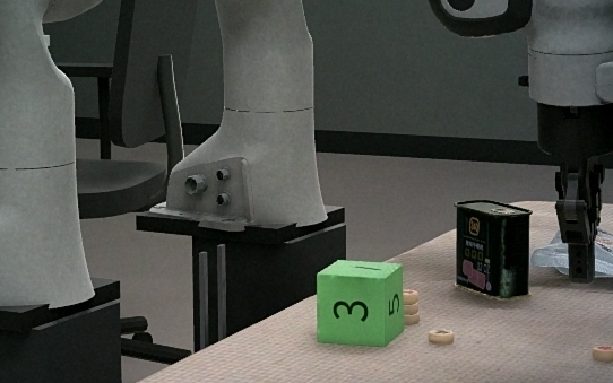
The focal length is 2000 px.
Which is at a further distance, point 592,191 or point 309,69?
point 309,69

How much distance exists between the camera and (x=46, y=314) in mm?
1985

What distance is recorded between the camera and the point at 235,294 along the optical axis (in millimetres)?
2438

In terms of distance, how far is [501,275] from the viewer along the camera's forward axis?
206.3 centimetres

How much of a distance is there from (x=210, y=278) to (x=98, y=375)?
41.7 centimetres

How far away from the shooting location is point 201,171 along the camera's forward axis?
8.036ft

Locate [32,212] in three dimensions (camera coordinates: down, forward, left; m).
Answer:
(0.021, 1.981, 0.273)

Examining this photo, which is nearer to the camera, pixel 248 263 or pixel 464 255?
pixel 464 255

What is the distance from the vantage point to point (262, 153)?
7.895 feet

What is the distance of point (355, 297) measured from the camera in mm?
1875

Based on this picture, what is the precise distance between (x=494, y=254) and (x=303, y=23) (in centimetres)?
47.2

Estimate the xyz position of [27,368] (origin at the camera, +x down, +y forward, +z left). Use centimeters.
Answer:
(17.6, 197.4, 27.6)

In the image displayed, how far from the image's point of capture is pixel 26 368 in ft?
6.477

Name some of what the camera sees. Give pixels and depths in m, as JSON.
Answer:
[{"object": "green cube", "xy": [350, 314], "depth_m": 1.879}]

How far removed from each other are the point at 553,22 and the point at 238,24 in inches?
28.08

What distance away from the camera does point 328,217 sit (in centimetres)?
248.8

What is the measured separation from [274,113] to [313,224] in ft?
0.499

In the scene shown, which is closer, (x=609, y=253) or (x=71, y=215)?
(x=71, y=215)
